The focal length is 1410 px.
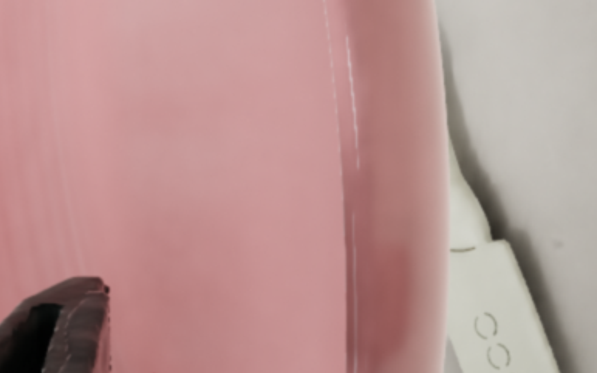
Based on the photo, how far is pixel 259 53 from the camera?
0.166 m

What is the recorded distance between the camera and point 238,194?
17.7 cm

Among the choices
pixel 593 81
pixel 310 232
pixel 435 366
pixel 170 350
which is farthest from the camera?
pixel 593 81

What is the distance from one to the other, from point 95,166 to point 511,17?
16.0 cm

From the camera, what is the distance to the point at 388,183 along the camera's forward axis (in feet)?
0.353

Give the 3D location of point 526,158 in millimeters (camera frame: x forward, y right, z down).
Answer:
(361, 58, -7)

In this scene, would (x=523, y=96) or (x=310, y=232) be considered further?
(x=523, y=96)

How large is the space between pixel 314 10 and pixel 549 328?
225mm

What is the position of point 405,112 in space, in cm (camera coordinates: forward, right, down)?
(11.0, 0.8, -0.6)

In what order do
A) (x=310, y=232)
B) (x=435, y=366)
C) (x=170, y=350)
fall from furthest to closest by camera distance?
(x=170, y=350)
(x=310, y=232)
(x=435, y=366)

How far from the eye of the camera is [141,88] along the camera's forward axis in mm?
207

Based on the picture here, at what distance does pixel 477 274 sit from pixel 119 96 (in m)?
0.170

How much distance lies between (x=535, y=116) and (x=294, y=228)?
205mm

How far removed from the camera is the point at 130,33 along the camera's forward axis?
20.8 centimetres

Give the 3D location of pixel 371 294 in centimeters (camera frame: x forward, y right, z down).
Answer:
(10.8, 0.6, 0.8)

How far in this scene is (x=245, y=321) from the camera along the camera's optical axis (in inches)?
7.10

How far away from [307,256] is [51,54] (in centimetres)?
10.0

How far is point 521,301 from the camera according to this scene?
0.356 m

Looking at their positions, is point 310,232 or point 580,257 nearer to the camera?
point 310,232

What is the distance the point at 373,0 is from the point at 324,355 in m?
0.062

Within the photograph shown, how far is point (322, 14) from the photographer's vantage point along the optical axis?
149mm

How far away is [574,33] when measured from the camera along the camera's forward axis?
13.65 inches
